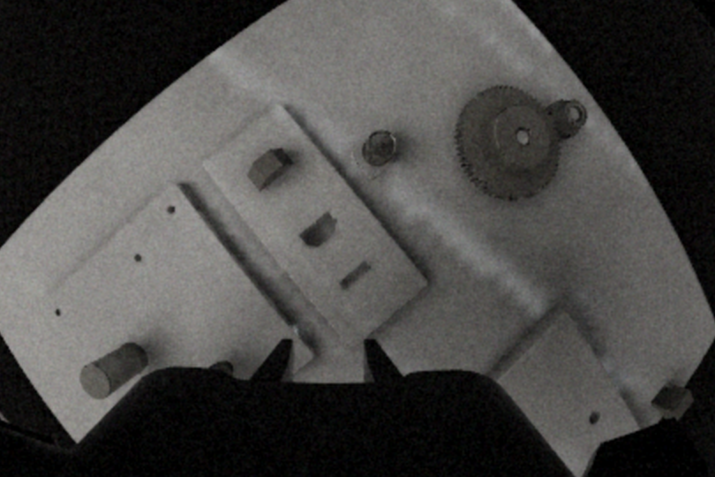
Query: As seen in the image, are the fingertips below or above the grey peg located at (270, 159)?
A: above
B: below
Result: B
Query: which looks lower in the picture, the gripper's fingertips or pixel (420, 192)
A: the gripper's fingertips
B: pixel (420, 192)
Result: A
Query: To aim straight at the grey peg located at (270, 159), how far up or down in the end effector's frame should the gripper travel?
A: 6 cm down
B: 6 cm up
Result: B
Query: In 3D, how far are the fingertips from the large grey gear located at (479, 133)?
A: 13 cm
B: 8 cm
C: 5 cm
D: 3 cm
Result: A
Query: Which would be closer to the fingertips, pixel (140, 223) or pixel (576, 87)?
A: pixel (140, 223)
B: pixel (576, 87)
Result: A
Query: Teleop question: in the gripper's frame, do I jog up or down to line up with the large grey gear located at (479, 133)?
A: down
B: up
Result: B
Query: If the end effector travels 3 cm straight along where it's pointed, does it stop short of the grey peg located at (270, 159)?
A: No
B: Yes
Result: B
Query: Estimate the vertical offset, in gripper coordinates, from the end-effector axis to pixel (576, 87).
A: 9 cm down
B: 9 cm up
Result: B
